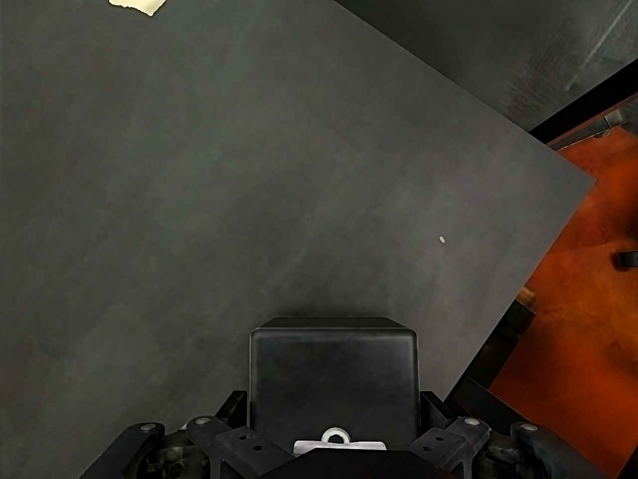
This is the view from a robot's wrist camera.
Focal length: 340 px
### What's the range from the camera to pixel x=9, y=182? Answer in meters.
0.236

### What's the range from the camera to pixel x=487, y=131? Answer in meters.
0.235

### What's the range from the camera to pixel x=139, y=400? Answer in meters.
0.221

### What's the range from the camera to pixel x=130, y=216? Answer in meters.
0.233

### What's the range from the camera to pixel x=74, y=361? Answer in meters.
0.224

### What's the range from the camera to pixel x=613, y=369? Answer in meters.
0.937

